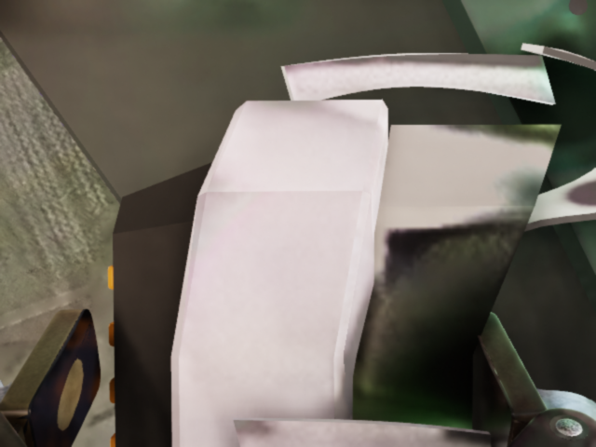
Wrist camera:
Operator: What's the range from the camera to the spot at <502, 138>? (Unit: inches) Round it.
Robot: About 6 inches.
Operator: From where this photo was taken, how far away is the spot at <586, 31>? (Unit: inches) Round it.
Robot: About 8 inches.
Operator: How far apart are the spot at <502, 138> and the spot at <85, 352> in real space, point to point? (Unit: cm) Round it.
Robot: About 11 centimetres.
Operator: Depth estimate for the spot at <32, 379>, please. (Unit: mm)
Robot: About 132 millimetres.
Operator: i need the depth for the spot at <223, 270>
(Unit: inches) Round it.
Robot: About 6 inches.
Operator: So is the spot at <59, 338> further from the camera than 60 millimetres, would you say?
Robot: Yes.
